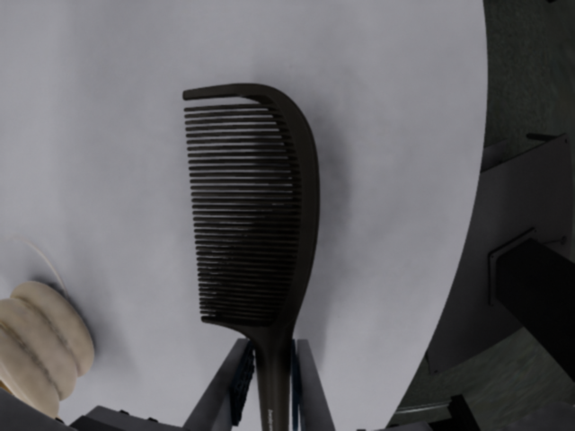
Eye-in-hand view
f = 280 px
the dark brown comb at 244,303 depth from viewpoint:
12 cm.
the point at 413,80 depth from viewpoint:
13 cm.
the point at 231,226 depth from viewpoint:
11 cm.
